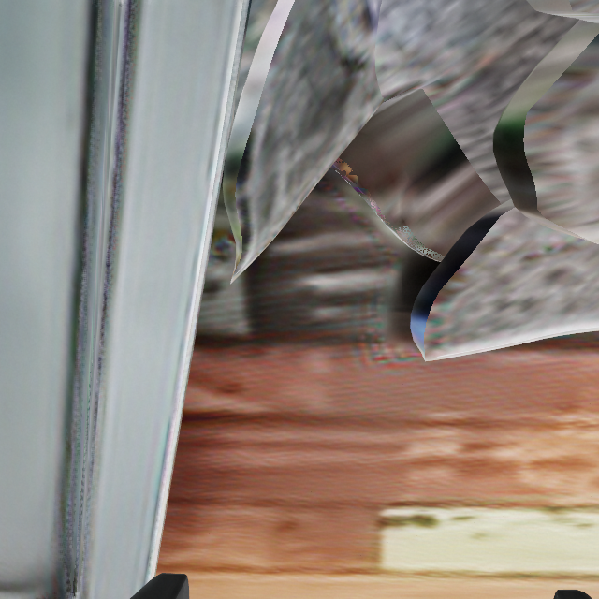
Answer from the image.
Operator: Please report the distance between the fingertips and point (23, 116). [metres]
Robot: I'd put it at 0.088 metres.
